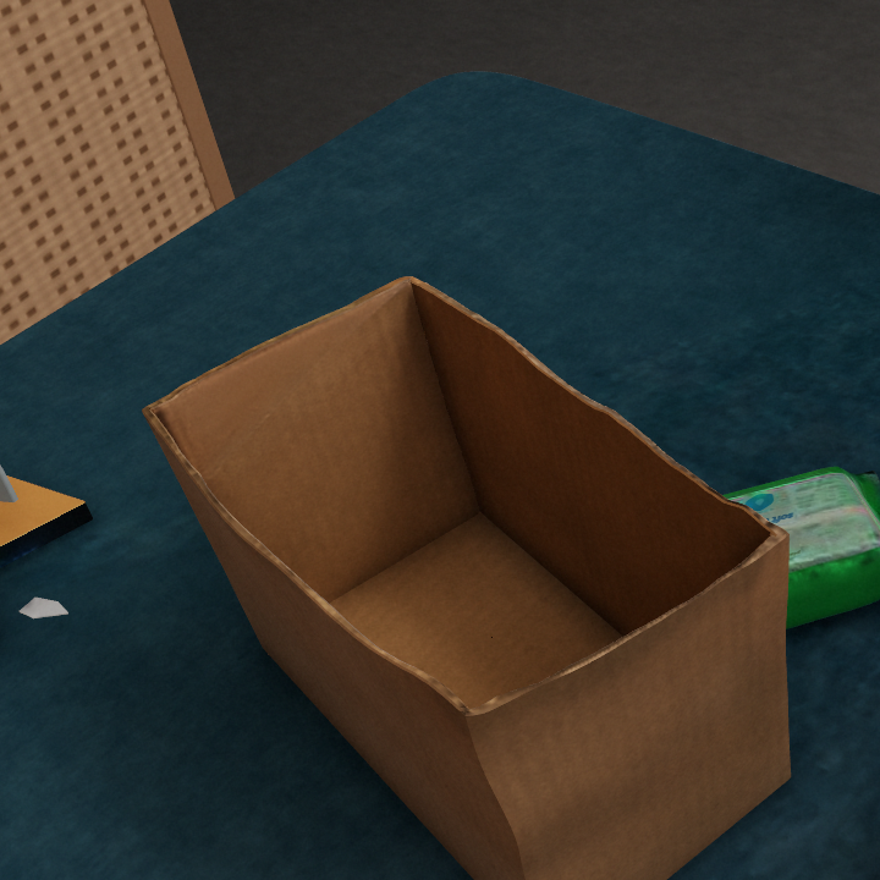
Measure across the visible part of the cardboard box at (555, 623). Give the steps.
Actual span ≈ 29.3 cm
Edges: (288, 331), (736, 822)
Apparent span = √((736 - 288)² + (822 - 331)²) = 665 px
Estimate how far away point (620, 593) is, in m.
0.67
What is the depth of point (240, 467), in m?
0.66
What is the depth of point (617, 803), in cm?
53.7
